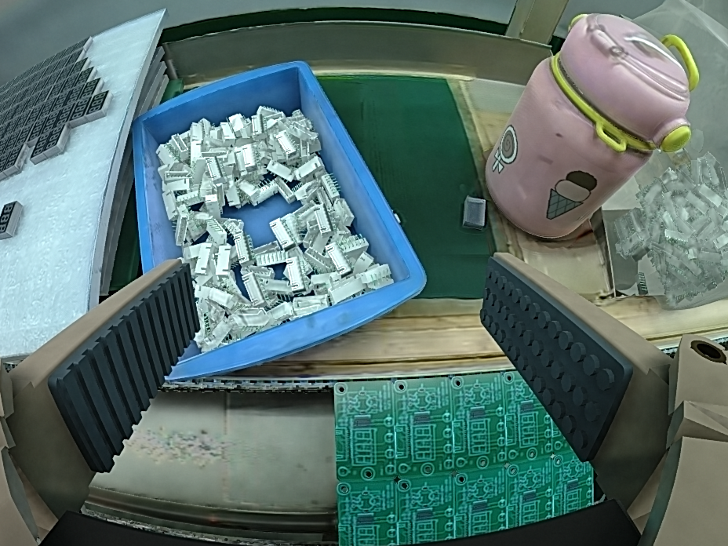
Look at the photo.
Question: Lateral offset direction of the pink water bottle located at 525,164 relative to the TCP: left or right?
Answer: To grasp the pink water bottle located at 525,164, the jaws have to slide right.

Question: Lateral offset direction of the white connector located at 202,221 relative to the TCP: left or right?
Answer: To grasp the white connector located at 202,221, the jaws have to slide left.

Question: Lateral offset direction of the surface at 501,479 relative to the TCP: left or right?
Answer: To grasp the surface at 501,479, the jaws have to slide right.

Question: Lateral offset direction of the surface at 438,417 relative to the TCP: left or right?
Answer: To grasp the surface at 438,417, the jaws have to slide right.

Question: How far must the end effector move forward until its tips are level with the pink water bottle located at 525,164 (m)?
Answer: The along-axis distance from the fingertips to the pink water bottle located at 525,164 works out to 0.109 metres.

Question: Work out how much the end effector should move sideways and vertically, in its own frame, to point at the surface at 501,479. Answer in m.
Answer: Aligning the claw with the surface at 501,479 in the end effector's frame takes 0.104 metres right and 0.151 metres down.

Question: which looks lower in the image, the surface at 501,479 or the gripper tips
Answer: The surface at 501,479 is lower in the image.

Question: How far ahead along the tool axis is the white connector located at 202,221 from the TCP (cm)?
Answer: Moving straight along its axis, the tool tip reaches the level of the white connector located at 202,221 after 13.0 centimetres.

